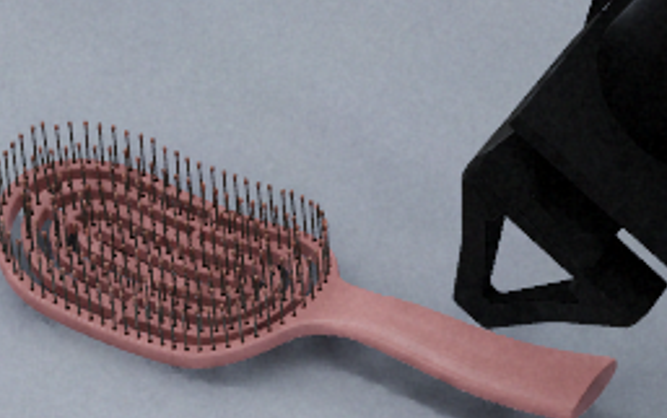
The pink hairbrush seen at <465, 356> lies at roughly 5.0 feet from the camera.
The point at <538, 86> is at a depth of 4.6 feet.
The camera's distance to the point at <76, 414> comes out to 5.1 feet.
